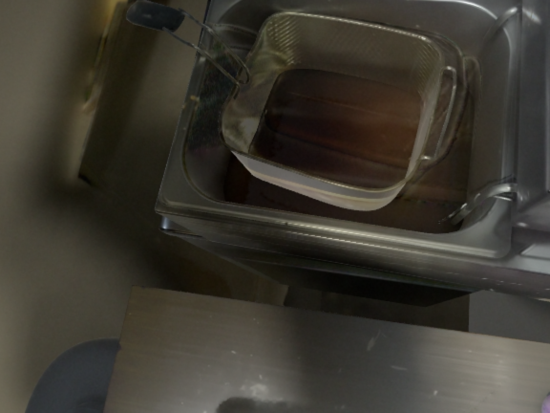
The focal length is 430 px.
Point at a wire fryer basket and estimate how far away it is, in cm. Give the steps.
Location: (340, 47)
Endpoints: (265, 181), (299, 11)
Apparent size = √((299 - 265)² + (181 - 11)²) = 173 px
Physical size ≈ 19.4 cm
Distance from the camera = focal length × physical size / apparent size = 430 × 19.4 / 173 = 48.2 cm
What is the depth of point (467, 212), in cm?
41.3
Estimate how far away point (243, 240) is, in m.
0.498
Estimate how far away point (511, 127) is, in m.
0.376
